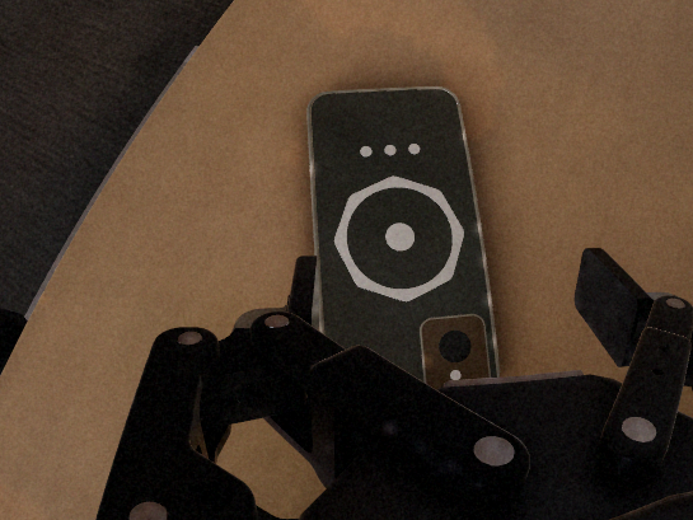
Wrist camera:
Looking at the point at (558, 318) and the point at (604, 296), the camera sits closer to the point at (604, 296).
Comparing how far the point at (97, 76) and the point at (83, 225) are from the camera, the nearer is the point at (83, 225).
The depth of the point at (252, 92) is 25 centimetres.
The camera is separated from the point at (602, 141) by 25 centimetres.
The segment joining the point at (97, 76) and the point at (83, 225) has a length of 101 centimetres.
